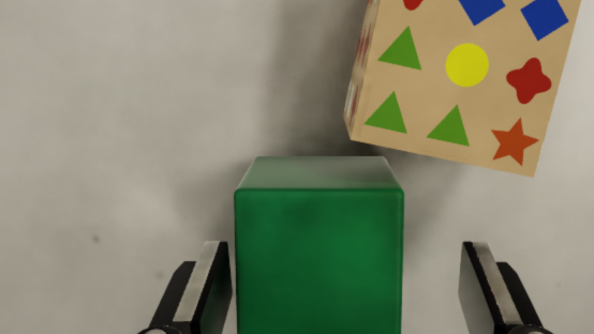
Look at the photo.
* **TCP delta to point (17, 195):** left by 122 millimetres; up by 4 millimetres; forward by 30 millimetres
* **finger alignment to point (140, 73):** left by 73 millimetres; up by 49 millimetres
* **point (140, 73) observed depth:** 199 millimetres
